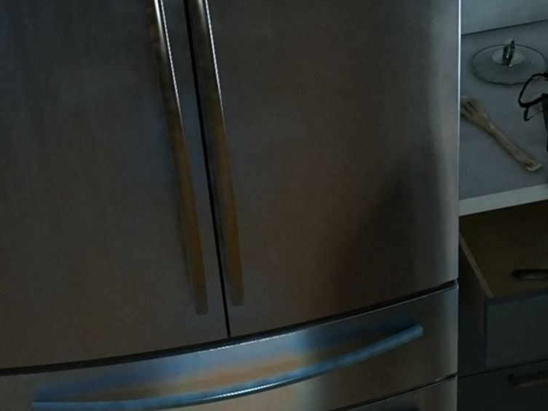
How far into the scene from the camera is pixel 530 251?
2.812m

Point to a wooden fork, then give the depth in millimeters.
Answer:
(471,110), 2913 millimeters

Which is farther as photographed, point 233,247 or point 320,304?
point 320,304

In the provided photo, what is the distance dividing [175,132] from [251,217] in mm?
296

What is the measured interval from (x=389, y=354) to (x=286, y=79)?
672 millimetres

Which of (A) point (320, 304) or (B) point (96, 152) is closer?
(B) point (96, 152)

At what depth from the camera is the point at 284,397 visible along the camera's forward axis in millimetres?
2542

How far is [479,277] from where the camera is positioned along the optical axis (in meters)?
2.588

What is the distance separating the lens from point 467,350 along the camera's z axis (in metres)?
2.944

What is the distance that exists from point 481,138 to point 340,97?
28.48 inches

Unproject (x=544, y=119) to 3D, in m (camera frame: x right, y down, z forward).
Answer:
(0.571, -0.182, 2.805)

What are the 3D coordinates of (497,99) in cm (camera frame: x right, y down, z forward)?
(49.8, -23.6, 295.6)

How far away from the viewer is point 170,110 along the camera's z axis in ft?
6.640

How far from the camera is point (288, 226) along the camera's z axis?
2.315 meters

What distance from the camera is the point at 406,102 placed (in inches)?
88.41

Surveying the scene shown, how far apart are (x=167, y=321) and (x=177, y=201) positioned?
0.863ft

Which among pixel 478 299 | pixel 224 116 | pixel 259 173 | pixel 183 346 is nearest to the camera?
pixel 224 116

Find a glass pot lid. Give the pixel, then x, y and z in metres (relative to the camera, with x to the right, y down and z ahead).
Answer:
(499,57), at (0.516, -0.338, 3.045)

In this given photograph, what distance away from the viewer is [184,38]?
206.6cm
